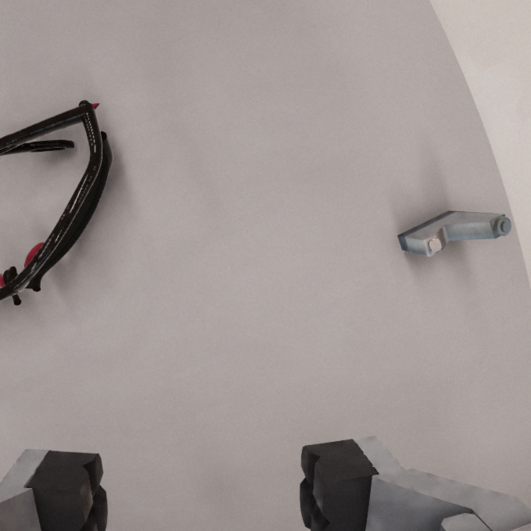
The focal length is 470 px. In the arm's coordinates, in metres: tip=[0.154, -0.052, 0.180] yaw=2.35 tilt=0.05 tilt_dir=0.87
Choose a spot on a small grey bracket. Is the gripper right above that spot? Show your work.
Small grey bracket: at (472, 227)
Where the gripper would land: (196, 320)
Gap right in the picture ≈ 0.117 m
Gap up in the picture ≈ 0.040 m
Picture right, in the arm's axes = (cos(yaw), sin(yaw)) = (cos(2.35), sin(2.35)) = (-0.703, 0.711)
Picture up, in the arm's axes = (-sin(yaw), cos(yaw)) = (-0.711, -0.703)
Move = gap right × picture right + gap up × picture up = 0.117 × (-0.703, 0.711) + 0.040 × (-0.711, -0.703) = (-0.111, 0.055) m
Target = tip + move = (0.154, -0.052) + (-0.111, 0.055) = (0.043, 0.003) m
Distance to move = √((-0.111)² + 0.055²) = 0.124 m
Lined up (within 0.02 m)? 0.124 ≥ 0.02, so no
